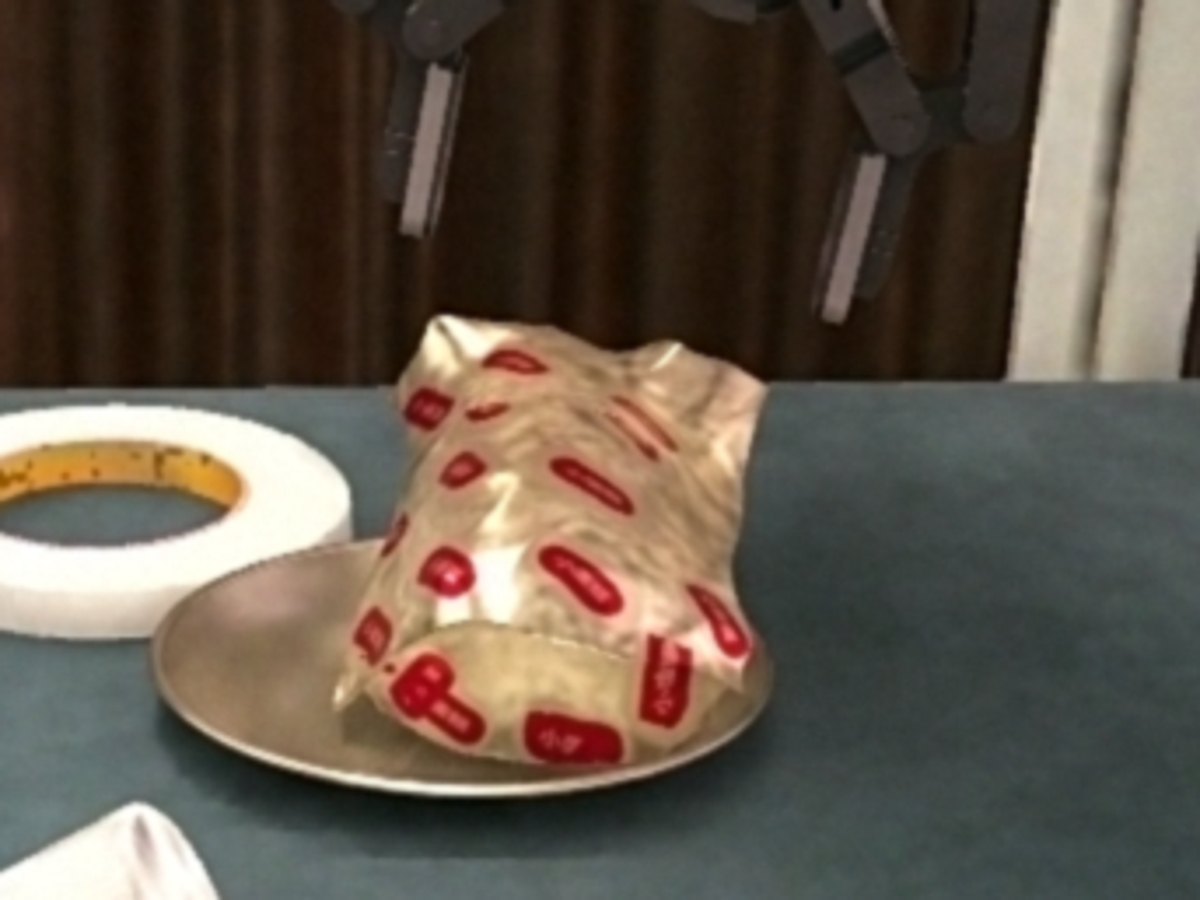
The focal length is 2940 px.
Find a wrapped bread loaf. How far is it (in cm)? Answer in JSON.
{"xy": [516, 460], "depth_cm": 63.2}
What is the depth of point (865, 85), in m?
0.61
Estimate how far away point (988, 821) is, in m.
0.61
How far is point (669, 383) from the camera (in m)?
0.71
